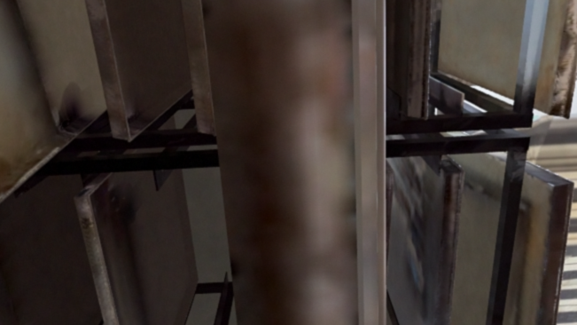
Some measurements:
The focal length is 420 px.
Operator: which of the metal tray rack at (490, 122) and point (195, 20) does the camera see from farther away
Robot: the metal tray rack at (490, 122)
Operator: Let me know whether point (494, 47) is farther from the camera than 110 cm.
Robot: no
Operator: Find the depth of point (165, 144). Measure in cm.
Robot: 58.2 cm
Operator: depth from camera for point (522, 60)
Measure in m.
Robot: 0.553 m
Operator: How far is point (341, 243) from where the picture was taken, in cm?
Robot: 6.2 cm
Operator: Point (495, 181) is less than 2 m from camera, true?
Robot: yes
